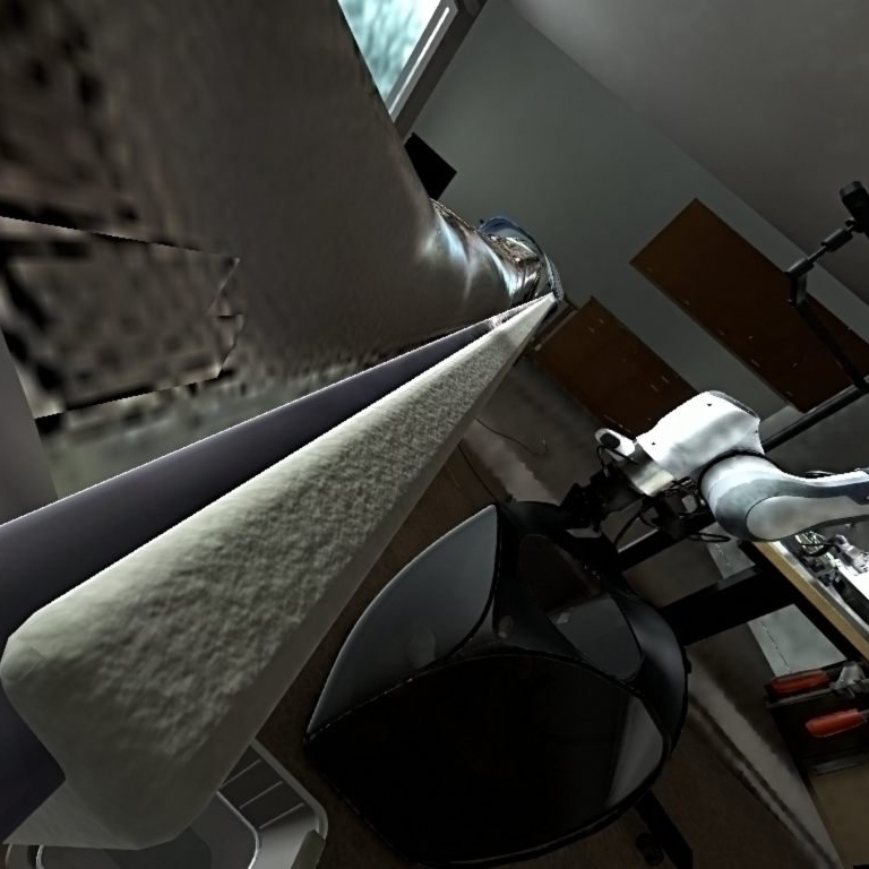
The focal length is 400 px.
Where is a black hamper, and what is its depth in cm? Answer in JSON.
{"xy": [544, 728], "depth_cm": 49.7}
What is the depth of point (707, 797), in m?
1.370
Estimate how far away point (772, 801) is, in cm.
159.5
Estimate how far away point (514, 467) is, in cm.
225.3
